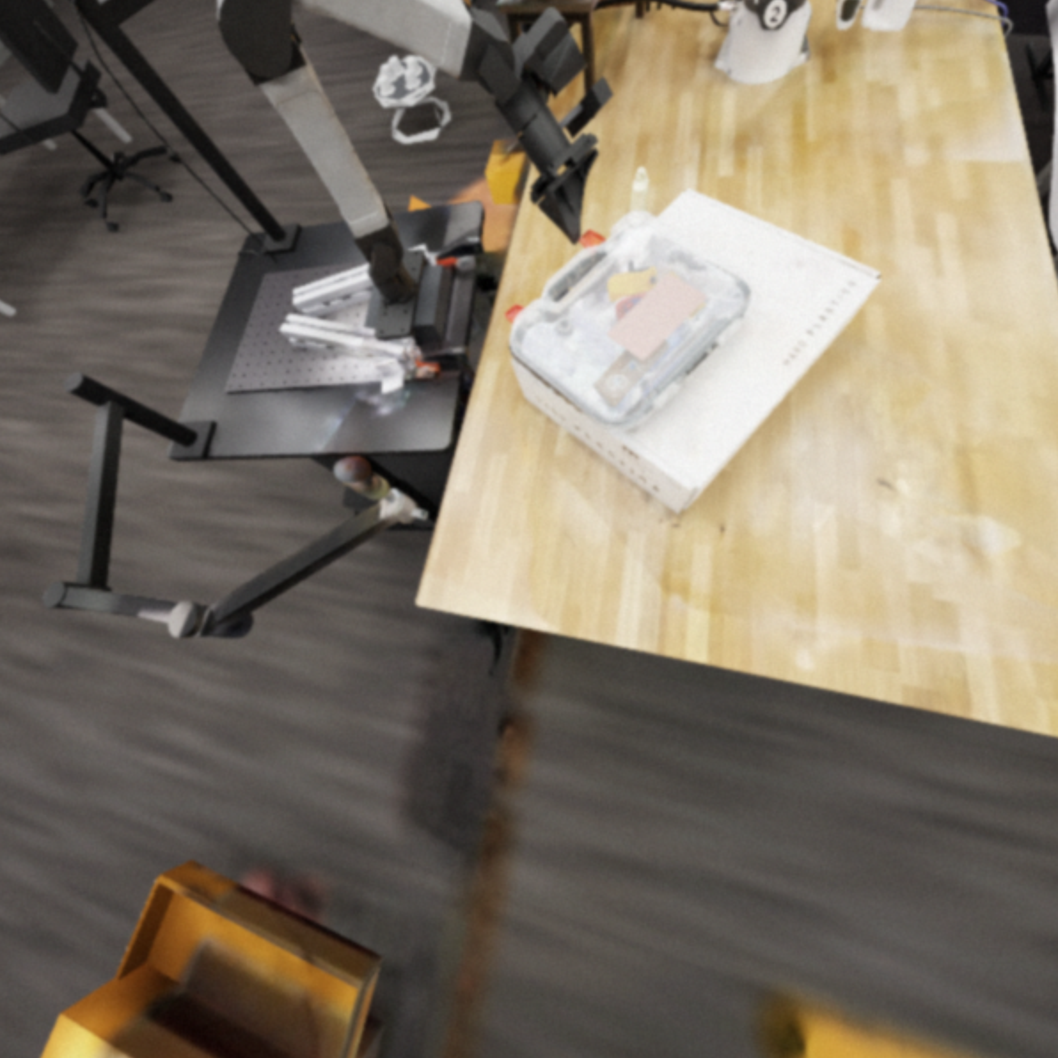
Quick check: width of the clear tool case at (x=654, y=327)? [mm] 275 mm
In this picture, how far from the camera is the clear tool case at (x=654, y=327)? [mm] 535 mm
